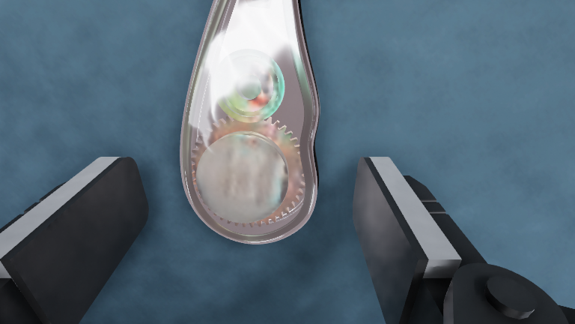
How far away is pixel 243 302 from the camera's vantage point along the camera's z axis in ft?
0.35

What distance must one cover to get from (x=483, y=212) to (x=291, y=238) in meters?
0.07

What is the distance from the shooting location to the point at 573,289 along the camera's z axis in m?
0.10

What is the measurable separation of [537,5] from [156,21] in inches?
4.40

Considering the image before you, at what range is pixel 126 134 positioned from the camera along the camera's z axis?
0.300ft

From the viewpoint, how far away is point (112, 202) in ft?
0.22

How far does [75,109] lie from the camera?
0.294 ft

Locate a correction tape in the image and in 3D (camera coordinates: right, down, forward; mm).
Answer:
(256, 150), at (-8, -3, 77)

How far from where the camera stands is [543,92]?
0.289 ft

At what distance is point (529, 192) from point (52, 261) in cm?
13.2

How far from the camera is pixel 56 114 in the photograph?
0.09 metres

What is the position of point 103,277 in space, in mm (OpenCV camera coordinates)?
(-42, 26, 64)

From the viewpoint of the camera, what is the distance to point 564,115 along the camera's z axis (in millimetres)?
90

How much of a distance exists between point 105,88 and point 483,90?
11.8cm

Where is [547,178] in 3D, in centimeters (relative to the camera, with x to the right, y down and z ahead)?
(8.7, 0.6, 9.5)
